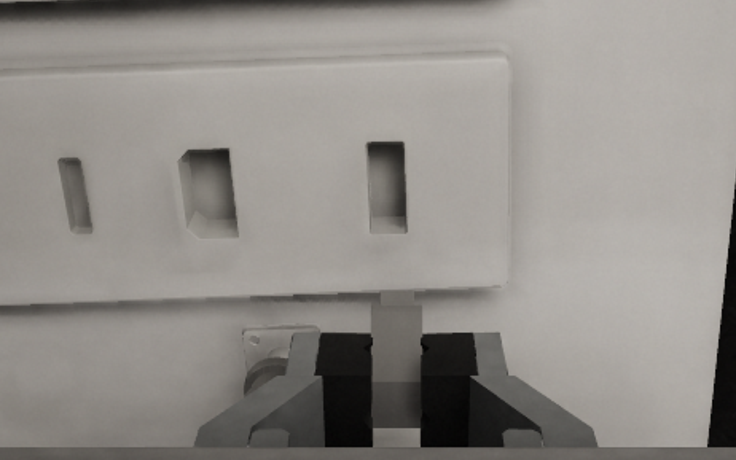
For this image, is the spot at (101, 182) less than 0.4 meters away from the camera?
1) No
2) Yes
2
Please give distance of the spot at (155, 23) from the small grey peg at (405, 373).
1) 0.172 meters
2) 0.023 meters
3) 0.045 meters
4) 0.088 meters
4
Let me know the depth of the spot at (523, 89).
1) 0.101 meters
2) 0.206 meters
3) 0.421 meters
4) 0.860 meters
2
